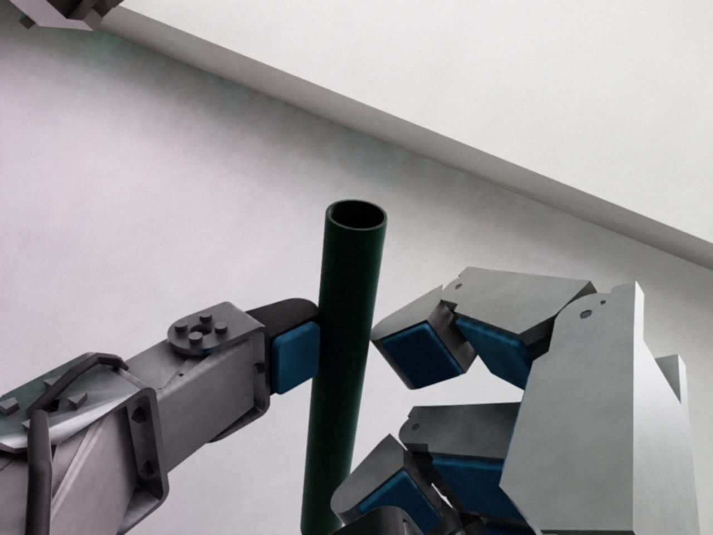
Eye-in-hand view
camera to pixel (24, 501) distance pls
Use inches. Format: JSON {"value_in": 3.9}
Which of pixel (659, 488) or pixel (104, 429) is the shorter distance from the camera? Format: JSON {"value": "pixel (659, 488)"}
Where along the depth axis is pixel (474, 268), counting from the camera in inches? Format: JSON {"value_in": 6.9}
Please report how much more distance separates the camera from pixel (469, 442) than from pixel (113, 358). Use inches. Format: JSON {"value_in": 1.0}
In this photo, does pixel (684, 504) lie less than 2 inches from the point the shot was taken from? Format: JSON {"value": false}
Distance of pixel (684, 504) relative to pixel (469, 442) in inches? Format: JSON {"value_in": 2.7}
